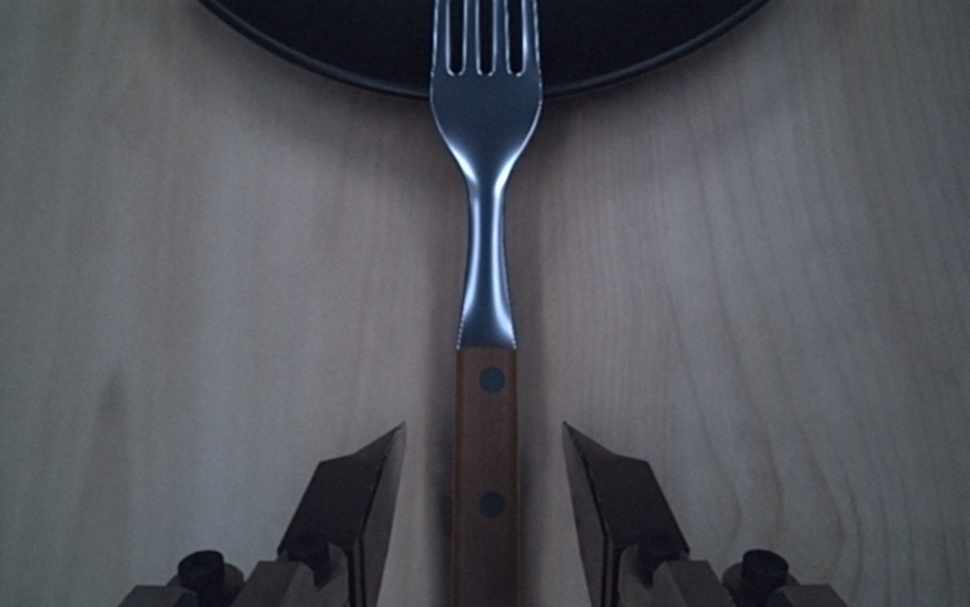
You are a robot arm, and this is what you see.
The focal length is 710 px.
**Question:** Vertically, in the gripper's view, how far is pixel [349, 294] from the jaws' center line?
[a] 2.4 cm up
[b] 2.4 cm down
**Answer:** [a] 2.4 cm up

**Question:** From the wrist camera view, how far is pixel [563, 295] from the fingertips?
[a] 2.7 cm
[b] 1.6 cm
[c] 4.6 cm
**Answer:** [c] 4.6 cm

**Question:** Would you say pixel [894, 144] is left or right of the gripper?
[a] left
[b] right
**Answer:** [b] right

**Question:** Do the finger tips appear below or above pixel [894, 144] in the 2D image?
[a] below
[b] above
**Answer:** [a] below

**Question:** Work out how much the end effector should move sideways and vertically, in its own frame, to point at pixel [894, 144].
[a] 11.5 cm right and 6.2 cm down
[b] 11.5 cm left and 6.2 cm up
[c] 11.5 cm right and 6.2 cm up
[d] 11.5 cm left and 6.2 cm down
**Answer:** [c] 11.5 cm right and 6.2 cm up

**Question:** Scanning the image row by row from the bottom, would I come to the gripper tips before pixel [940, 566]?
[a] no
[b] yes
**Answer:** [a] no

